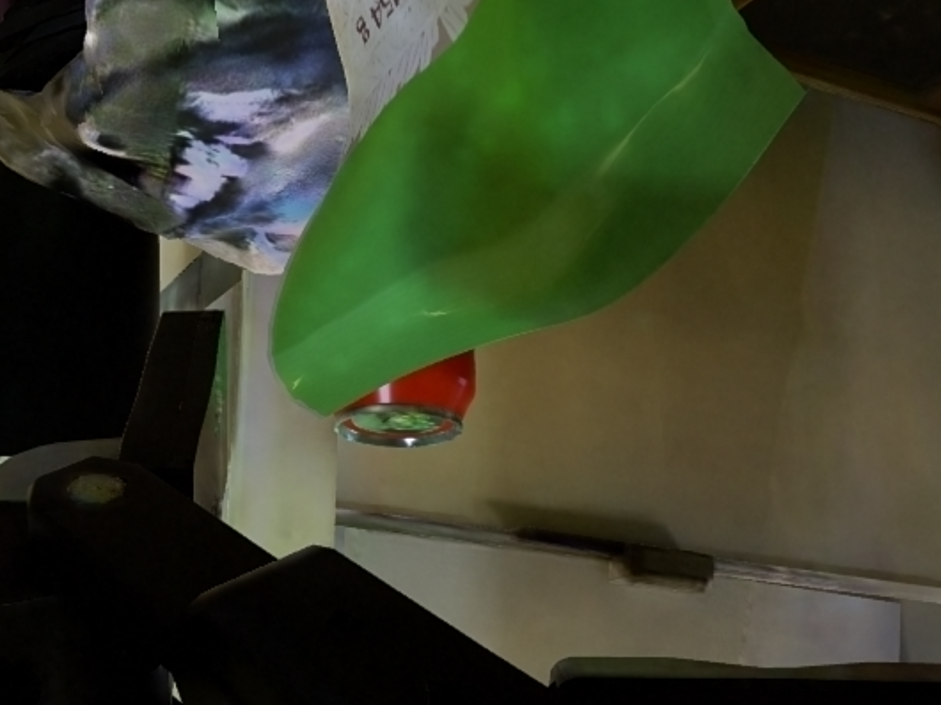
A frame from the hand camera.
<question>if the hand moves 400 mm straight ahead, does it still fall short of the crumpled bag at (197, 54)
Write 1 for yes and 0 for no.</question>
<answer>0</answer>
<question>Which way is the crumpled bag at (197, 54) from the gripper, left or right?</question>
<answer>Pretty sure it's left.</answer>
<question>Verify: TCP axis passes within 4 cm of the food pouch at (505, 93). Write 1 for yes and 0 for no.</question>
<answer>1</answer>
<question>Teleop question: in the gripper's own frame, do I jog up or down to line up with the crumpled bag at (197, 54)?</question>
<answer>Move the gripper down.</answer>
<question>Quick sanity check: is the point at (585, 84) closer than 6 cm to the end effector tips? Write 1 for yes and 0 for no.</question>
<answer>1</answer>
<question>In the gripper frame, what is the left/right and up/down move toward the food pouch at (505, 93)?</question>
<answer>It's 7 mm left and 25 mm up.</answer>
